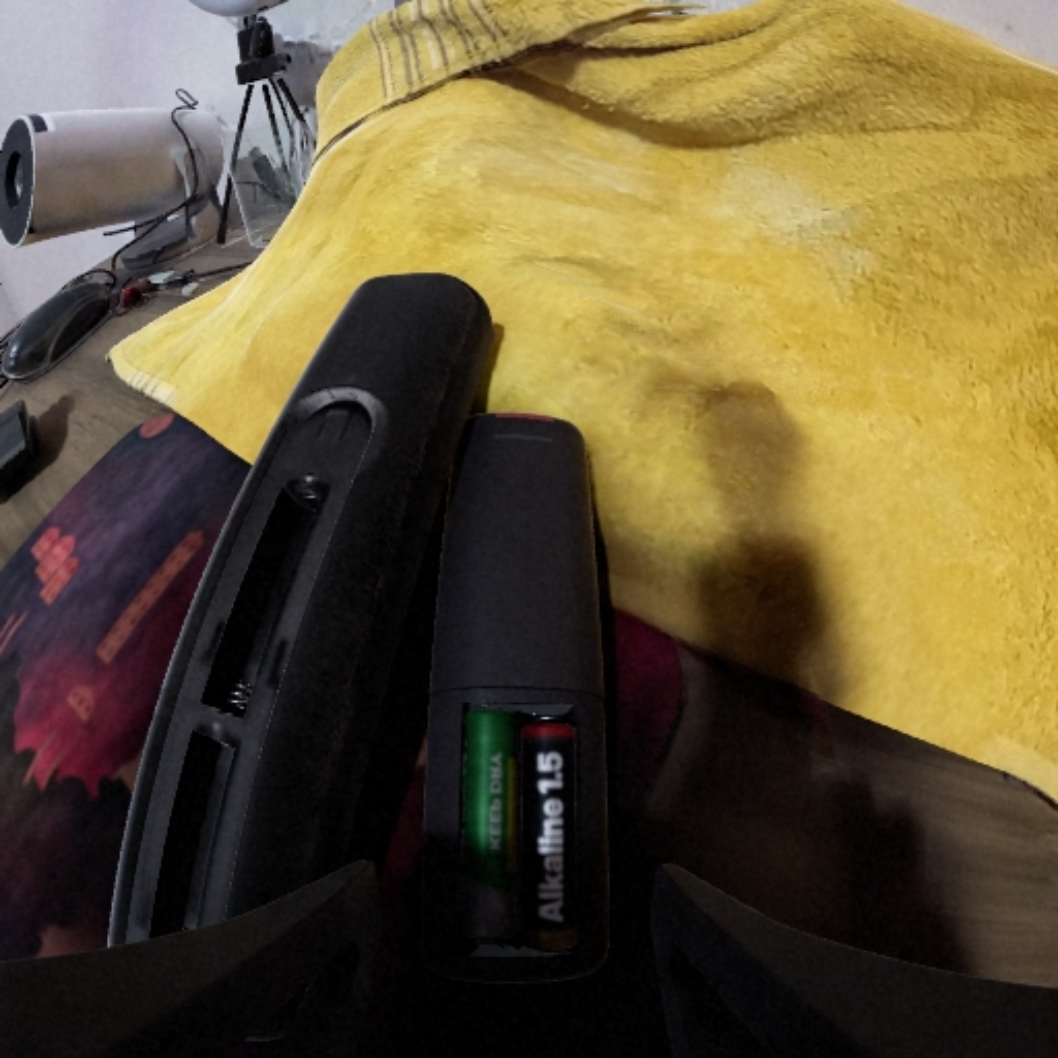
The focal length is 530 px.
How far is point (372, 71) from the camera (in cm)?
20.6
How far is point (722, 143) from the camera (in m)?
0.18
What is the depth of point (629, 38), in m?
0.16
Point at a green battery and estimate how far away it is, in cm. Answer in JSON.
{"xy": [484, 842], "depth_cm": 8.0}
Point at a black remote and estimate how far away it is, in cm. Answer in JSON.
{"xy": [337, 463], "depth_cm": 10.4}
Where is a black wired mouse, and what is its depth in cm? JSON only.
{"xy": [46, 344], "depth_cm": 22.0}
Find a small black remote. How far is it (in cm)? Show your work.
Location: (519, 527)
Opposite edges: (429, 697), (605, 697)
Size in pixels = 605 − 429 = 176 px
Physical size ≈ 3.5 cm
Distance = focal length × physical size ÷ size in pixels = 530 × 3.5 ÷ 176 = 10.5 cm
